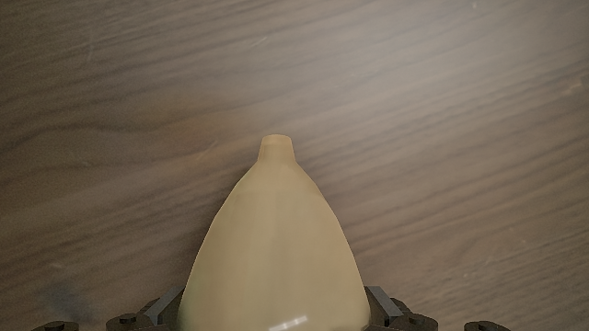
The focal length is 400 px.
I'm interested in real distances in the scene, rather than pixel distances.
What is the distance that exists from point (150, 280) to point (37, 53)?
12.6 cm

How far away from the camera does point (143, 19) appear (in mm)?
198

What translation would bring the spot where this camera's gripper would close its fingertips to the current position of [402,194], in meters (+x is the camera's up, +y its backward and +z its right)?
(0.045, -0.035, 0.061)

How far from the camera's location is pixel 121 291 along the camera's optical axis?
0.641 feet

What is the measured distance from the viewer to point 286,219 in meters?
0.13

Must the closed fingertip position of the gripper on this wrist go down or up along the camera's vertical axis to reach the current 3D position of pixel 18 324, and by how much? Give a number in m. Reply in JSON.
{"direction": "down", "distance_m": 0.019}

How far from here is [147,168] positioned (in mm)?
197

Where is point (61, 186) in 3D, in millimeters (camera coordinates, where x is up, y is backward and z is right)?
(-10, -196, -115)

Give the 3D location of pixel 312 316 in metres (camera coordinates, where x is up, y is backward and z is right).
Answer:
(-0.044, -0.115, 0.005)

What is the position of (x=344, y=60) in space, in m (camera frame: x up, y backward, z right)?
(0.053, -0.198, 0.025)

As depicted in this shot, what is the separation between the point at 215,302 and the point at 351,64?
131 mm

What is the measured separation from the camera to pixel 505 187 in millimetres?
197

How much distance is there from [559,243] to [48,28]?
0.903 feet

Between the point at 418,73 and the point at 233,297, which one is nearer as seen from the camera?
the point at 233,297

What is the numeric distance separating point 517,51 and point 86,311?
25.0cm

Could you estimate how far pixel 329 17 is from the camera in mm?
198

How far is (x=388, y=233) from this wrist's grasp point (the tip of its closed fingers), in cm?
6.9

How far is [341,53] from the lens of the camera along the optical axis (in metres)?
0.20

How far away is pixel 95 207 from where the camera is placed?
0.644ft

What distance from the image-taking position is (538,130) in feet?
0.65

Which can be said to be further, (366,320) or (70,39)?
(70,39)

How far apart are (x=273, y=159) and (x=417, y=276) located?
9.9 cm

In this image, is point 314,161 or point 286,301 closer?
point 286,301

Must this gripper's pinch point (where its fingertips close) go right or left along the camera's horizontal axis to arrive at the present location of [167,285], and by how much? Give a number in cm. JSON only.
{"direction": "left", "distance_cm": 5.5}

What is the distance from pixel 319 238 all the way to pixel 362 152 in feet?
0.25
